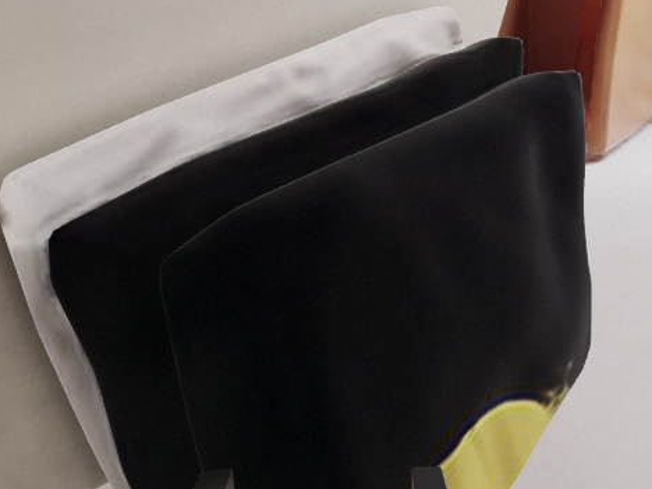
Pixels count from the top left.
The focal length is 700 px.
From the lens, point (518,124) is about 280 mm away.
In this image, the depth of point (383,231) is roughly 199 mm.
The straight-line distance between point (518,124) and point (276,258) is 148 mm.
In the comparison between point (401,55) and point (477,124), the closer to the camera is point (477,124).
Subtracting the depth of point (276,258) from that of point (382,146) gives 64 mm.
